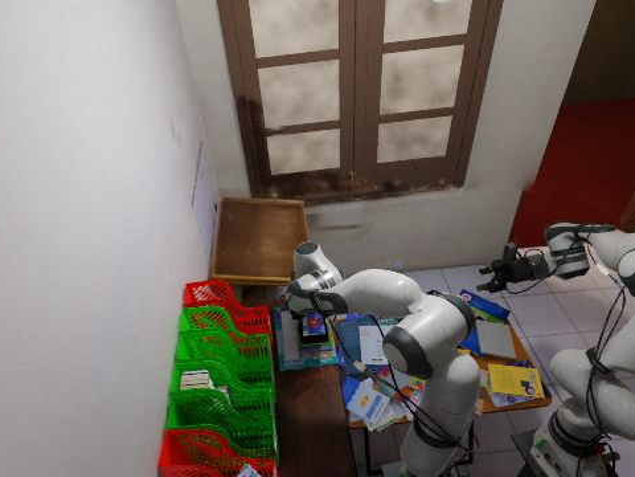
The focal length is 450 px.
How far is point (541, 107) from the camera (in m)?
2.207
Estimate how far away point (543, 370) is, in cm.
235.4
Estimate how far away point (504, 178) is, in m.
2.479
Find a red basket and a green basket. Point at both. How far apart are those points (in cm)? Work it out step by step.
Red basket: at (192, 300), depth ≈ 146.9 cm
Green basket: at (183, 423), depth ≈ 120.1 cm
Offset across the image ≈ 29.6 cm
Depth offset = 146.9 − 120.1 = 26.8 cm
Total distance = √(offset across the image² + depth offset²) = √(29.6² + 26.8²) = 39.9 cm
